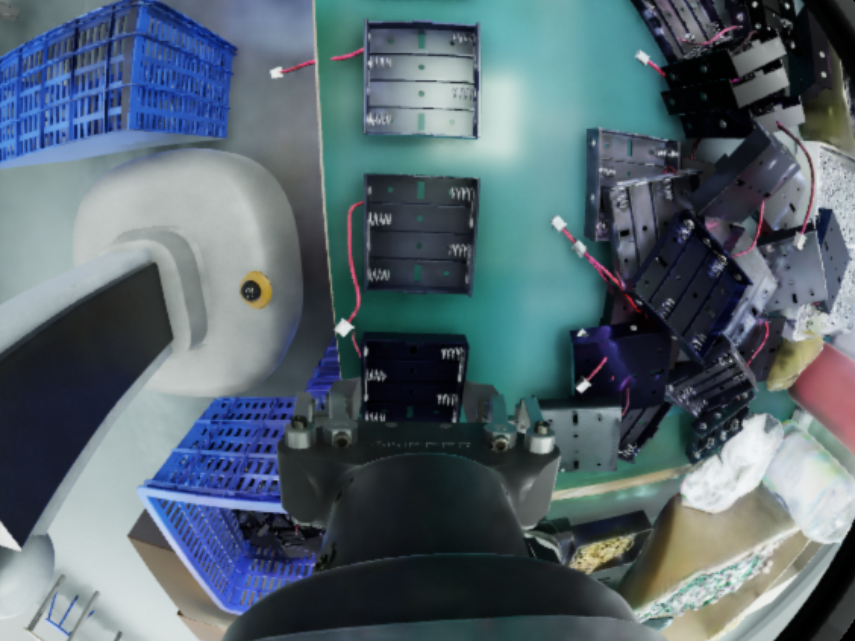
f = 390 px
Relative to the gripper, the blue crate at pixel 190,494 is on the left.
Projected onto the approach axis, the distance from the fingertips to the blue crate at pixel 190,494 comes to 8.1 inches.
To point straight at the blue crate at pixel 190,494, the robot's hand shifts in its camera picture down.
